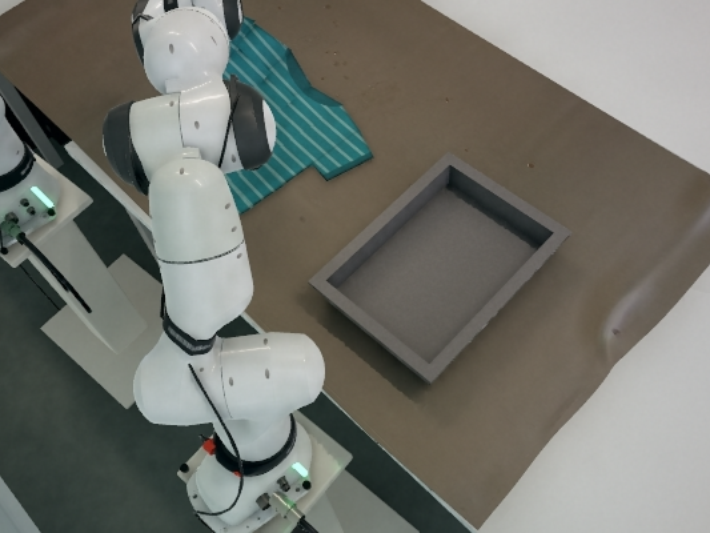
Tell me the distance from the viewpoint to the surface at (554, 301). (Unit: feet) 4.2 feet from the camera.
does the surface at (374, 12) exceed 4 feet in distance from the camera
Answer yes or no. yes
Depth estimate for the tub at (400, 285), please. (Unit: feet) Depth: 4.3 feet.
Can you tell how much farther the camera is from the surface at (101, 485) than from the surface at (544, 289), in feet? by 2.1 feet
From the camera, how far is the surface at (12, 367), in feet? Looks like 7.0 feet.
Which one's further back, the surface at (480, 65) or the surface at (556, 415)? The more distant is the surface at (480, 65).
